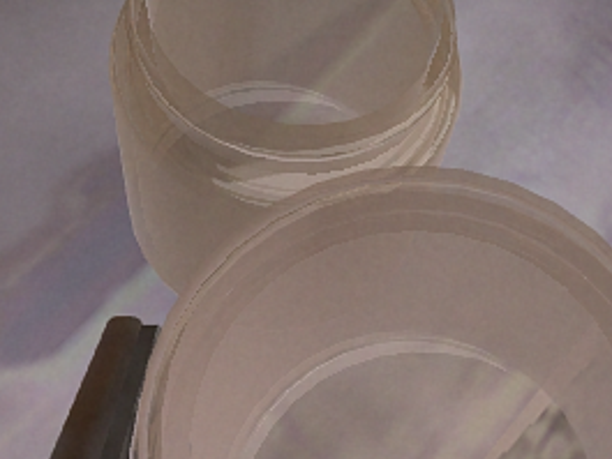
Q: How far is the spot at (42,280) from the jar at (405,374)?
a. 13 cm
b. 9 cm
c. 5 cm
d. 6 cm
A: b
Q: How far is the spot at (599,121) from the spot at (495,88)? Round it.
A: 3 cm
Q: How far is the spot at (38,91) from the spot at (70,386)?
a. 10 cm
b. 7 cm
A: b
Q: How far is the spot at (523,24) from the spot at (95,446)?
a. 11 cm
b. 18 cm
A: b
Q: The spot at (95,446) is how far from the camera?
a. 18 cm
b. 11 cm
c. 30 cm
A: b
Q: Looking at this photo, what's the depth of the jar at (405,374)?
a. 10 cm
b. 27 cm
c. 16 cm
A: c
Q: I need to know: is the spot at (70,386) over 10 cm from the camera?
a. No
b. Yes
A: b
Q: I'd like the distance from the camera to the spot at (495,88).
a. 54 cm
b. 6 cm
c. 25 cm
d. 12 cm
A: c
